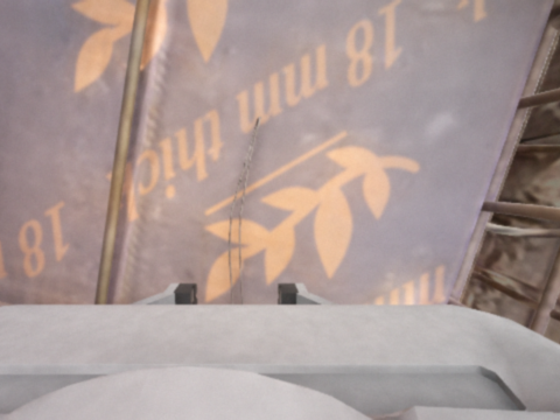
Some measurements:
- distance camera the spot at pixel x=442, y=186
(in mm)
- 207 millimetres, roughly.
- the depth at the spot at pixel x=79, y=221? (in mm)
- About 185 millimetres from the camera.
- Length of the straight line joining the spot at pixel x=466, y=294 and the spot at pixel x=72, y=182? (in mm)
- That's roughly 553 millimetres.
- Checking: how far is the spot at pixel x=474, y=404 from my camera right now? (in mm)
- Maybe 69 millimetres.
- Looking at this photo, what's the depth of the spot at pixel x=72, y=182? (in mm)
- I'd estimate 182 millimetres.
- When you look at this photo, can you tell me which of the two, the spot at pixel x=361, y=333 or the spot at pixel x=466, y=294, is positioned farther away from the camera that took it?
- That's the spot at pixel x=466, y=294.
- Say the depth of the spot at pixel x=0, y=124. (in mm)
- I'd estimate 173 millimetres.
